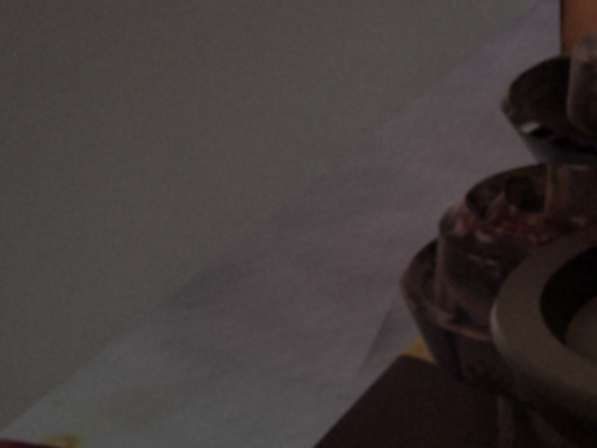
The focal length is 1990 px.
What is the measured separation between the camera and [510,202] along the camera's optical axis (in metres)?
0.74

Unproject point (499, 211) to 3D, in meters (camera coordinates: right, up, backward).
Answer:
(0.074, 0.005, -0.737)

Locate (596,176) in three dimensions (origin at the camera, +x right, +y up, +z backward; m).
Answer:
(0.109, 0.017, -0.730)

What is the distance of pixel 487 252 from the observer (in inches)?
28.23

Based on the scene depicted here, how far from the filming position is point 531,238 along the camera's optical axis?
70.8 cm

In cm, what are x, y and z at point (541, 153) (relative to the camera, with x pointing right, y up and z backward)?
(10.6, 3.1, -86.7)

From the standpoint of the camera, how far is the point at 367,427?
826mm

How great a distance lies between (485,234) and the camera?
0.72m

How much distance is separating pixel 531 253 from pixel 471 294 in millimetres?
29

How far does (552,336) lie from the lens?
1.998ft

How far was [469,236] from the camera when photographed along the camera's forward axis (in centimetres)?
72.7

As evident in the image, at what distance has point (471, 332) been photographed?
70.6 cm

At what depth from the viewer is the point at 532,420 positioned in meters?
0.75
